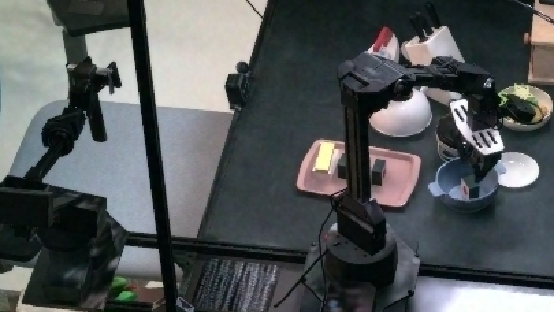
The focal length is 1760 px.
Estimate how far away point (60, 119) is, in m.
3.04
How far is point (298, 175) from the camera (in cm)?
336.0
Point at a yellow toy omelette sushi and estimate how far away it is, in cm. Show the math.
Pixel: (327, 166)
Endpoints: (320, 180), (332, 143)
Size in the image = √((332 − 320)² + (180 − 143)²) = 39 px
Actual size ≈ 7.8 cm
Distance from the camera = focal length × actual size / size in the image = 1760 × 7.8 / 39 = 352.0 cm
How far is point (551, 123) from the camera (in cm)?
348.2
